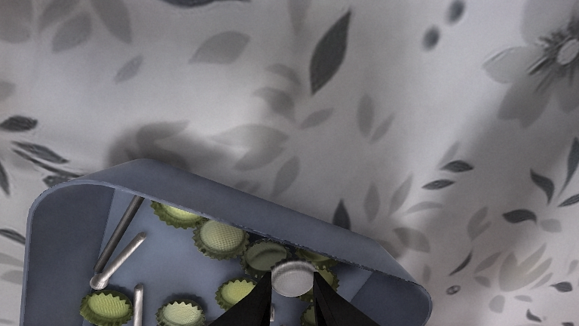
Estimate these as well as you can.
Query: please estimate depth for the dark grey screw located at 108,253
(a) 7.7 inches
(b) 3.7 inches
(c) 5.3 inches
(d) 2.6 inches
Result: c
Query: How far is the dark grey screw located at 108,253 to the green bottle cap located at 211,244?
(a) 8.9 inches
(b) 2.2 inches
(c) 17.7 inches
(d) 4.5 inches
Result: b
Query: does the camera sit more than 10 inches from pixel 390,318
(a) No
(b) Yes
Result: a
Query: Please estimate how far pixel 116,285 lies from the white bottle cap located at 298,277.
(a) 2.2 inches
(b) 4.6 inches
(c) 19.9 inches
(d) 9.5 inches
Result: b
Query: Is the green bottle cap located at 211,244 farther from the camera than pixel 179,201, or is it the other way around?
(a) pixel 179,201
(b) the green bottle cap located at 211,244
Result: b
